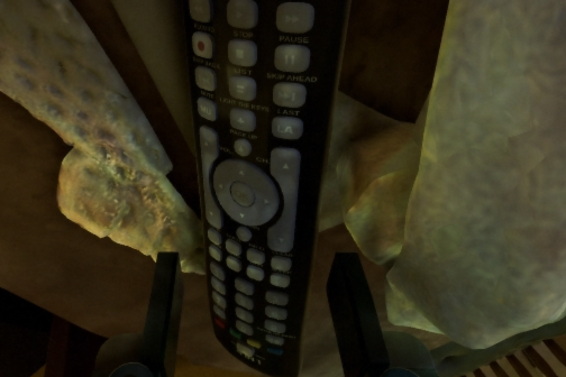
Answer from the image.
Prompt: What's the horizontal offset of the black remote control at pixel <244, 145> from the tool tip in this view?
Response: Looks like 0.5 cm to the left.

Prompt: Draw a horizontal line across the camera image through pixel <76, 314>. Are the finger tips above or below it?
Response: In the camera image, the finger tips are above pixel <76, 314>.

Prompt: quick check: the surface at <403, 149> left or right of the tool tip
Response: Confirmed: right.

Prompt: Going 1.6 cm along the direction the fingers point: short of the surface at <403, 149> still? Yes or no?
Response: yes

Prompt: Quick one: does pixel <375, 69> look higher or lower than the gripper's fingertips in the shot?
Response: In the shot, pixel <375, 69> appears higher than the gripper's fingertips.

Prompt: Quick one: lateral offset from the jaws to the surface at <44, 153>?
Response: Should be 8.1 cm to the left.

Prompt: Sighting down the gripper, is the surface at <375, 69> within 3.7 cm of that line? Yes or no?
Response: no

